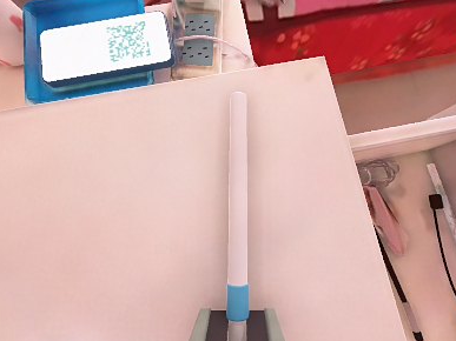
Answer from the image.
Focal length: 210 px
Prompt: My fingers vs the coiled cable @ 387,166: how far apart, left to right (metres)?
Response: Lining my fingers up with the coiled cable @ 387,166 takes a sideways move of 0.177m to the right.

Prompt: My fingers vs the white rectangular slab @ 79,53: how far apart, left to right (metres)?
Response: Lining my fingers up with the white rectangular slab @ 79,53 takes a sideways move of 0.186m to the left.

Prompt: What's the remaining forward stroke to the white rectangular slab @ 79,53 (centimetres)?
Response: The along-axis distance from the fingertips to the white rectangular slab @ 79,53 works out to 19.4cm.

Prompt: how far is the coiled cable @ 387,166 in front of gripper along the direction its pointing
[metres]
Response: For the fingertips to be even with the coiled cable @ 387,166, the arm must advance 0.181m.

